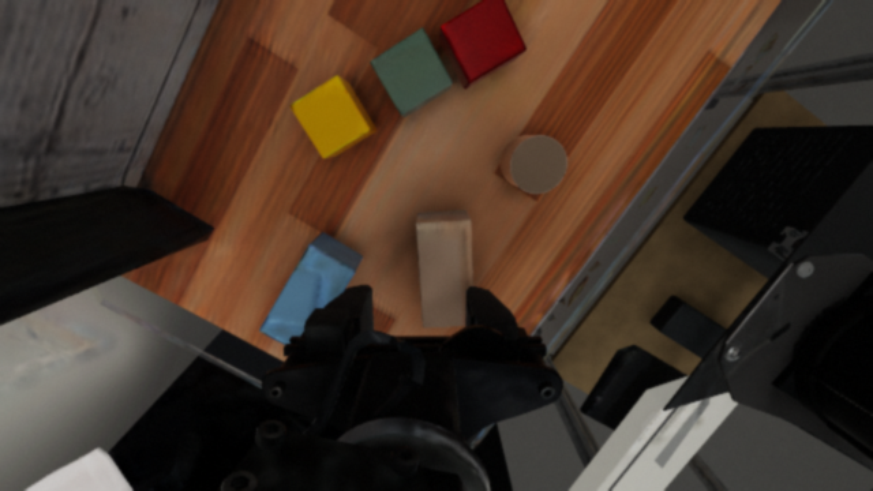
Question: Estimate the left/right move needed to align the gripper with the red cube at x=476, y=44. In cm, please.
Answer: From here, 2.7 cm right.

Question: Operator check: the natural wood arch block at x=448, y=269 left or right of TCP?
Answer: The answer is right.

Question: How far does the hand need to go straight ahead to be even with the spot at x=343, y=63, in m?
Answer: The spot at x=343, y=63 is 0.051 m ahead.

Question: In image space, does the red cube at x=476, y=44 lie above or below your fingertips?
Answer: The red cube at x=476, y=44 appears above the fingertips in the picture.

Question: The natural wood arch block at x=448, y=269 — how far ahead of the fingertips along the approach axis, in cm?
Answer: Approximately 2.3 cm.

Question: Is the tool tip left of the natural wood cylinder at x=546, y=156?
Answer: Yes

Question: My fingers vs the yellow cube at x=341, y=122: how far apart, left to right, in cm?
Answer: It comes to 3.8 cm left.

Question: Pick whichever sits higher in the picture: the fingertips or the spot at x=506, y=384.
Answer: In the picture, the fingertips appear higher than the spot at x=506, y=384.

